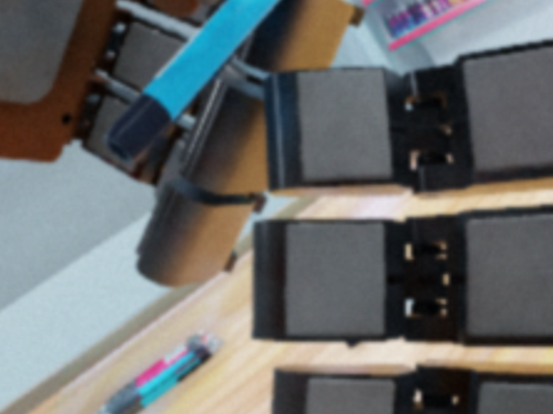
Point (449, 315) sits 13.9 centimeters from the camera.
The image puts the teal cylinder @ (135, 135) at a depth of 12.2 centimeters.
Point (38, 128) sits 23.9 centimeters from the camera.
